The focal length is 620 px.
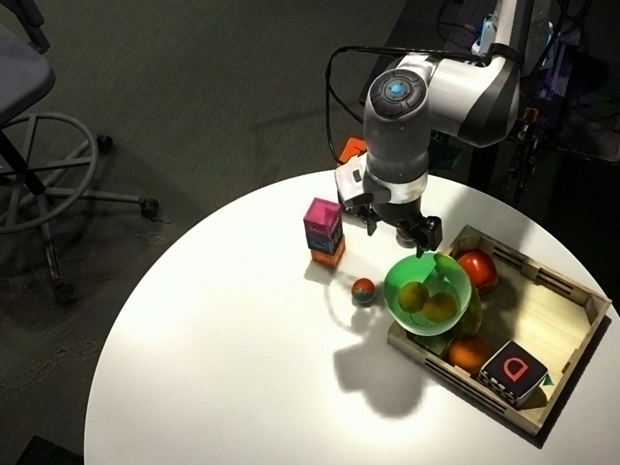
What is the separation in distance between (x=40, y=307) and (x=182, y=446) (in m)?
1.277

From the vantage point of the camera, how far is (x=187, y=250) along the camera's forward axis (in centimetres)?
132.4

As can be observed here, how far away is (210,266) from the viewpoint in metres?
1.297

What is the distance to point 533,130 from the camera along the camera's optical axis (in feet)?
4.512

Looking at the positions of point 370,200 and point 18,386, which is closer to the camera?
point 370,200

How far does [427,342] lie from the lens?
1099 mm

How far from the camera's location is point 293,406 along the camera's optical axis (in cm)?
111.8

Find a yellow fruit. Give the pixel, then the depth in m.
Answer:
(417, 299), 1.092 m

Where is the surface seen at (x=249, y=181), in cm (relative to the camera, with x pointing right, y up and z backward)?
(-22.8, 19.5, -236.3)

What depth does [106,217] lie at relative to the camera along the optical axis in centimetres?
234.2

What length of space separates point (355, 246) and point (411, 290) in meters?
0.221

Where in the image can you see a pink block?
[319, 213]

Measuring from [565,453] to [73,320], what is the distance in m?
1.640

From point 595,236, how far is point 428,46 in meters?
0.973

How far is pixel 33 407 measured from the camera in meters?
1.967

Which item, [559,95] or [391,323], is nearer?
[391,323]

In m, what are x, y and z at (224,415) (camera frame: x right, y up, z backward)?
(-0.154, -0.329, -1.121)

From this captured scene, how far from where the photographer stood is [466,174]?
2272mm

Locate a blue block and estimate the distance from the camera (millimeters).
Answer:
[315,242], 1205 millimeters

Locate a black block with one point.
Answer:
[502,373]

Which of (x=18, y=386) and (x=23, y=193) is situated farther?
(x=23, y=193)
